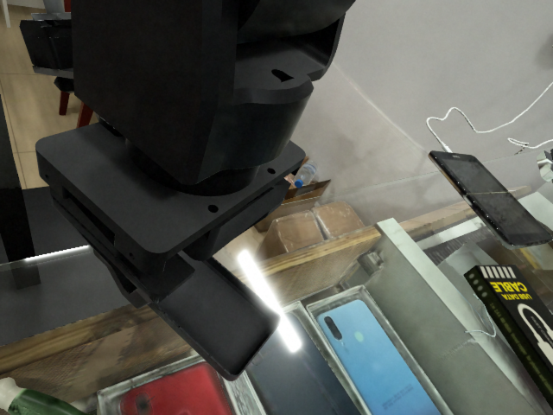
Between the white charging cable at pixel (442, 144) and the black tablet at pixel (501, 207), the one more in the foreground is the black tablet.
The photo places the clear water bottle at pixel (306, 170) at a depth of 152.2 centimeters.
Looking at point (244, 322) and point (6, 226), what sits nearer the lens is point (244, 322).
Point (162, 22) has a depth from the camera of 8.3 centimeters.
